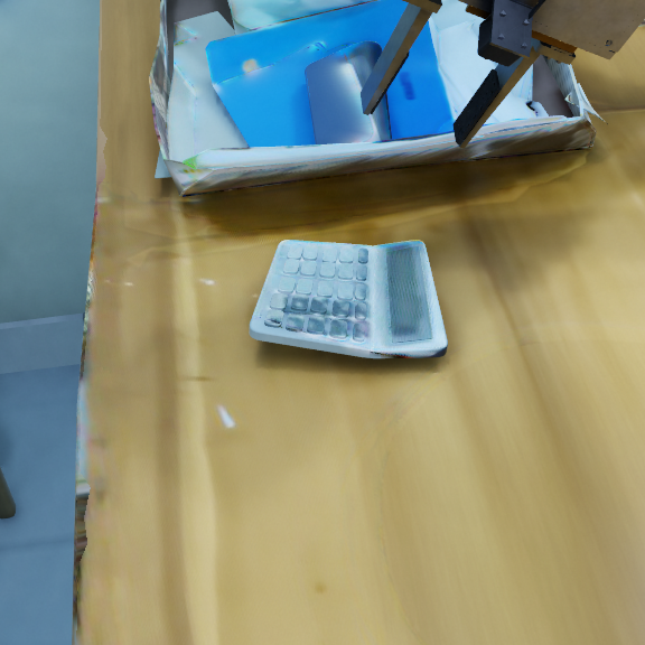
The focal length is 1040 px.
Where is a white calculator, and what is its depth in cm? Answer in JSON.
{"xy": [310, 298], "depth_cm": 71.6}
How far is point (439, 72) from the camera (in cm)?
88.5
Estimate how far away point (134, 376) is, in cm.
71.5
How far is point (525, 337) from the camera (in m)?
0.710
